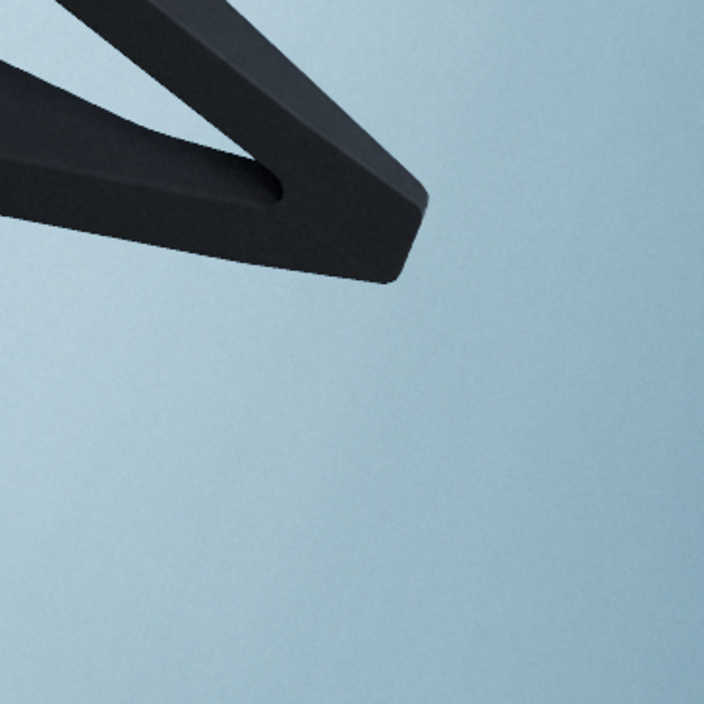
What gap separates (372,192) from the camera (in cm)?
63.4

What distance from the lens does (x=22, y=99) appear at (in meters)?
0.66

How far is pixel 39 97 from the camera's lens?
0.66 meters

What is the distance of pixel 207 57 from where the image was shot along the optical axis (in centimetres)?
62.7

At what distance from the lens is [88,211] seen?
0.65 meters

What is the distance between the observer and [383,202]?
63.5cm

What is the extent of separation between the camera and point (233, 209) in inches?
25.33

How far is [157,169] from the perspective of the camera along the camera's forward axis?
647 millimetres
